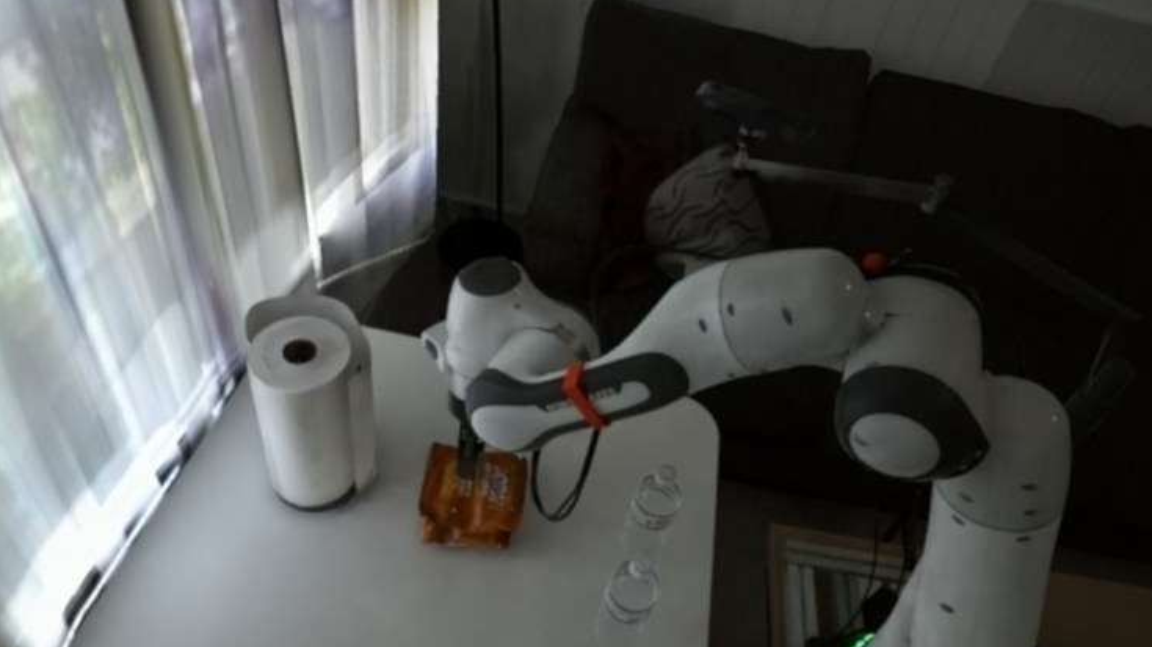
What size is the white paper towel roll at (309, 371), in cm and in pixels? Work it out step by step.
True size ≈ 30.8 cm
Endpoints: (305, 294), (316, 505)
Size in the image = sqrt((316 - 305)^2 + (505 - 294)^2) = 211 px
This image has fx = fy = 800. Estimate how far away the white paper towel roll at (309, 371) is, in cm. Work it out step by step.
Depth = focal length * true size / size in the image = 800 * 30.8 / 211 = 116.8 cm
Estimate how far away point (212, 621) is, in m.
1.033
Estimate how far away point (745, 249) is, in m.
2.186
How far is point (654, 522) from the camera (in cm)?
110.9
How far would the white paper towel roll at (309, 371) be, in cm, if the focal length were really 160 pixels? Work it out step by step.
Depth = focal length * true size / size in the image = 160 * 30.8 / 211 = 23.4 cm
